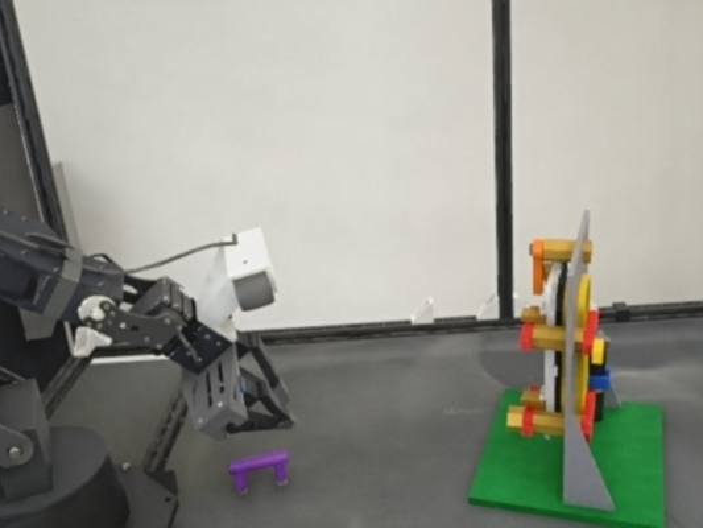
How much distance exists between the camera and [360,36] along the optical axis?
6.498 feet

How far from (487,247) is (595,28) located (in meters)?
0.66

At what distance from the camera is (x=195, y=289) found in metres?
2.26

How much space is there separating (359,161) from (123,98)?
2.201ft

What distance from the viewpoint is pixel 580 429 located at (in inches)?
26.26

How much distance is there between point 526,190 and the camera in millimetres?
2118

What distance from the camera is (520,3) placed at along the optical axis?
193.9cm

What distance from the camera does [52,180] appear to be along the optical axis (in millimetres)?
986

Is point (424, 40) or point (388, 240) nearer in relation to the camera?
point (424, 40)

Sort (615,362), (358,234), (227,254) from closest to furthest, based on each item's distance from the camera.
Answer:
(227,254), (615,362), (358,234)

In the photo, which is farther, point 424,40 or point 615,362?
point 424,40

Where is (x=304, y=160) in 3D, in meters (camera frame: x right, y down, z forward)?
(-0.133, -0.291, 2.105)

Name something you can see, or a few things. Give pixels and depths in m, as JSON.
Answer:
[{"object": "lever", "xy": [587, 349], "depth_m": 0.631}, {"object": "grab handle", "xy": [281, 458], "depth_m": 0.739}, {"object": "upright grey panel", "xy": [561, 482], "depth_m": 0.707}, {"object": "rounded white panel", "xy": [549, 304], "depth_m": 0.663}]

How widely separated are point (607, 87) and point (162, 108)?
3.972 ft

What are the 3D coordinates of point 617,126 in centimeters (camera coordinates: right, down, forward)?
(73.0, -37.8, 204.5)

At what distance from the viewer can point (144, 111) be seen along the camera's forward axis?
2069 mm

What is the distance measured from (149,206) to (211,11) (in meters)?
0.58

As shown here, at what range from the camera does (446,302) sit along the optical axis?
2249mm
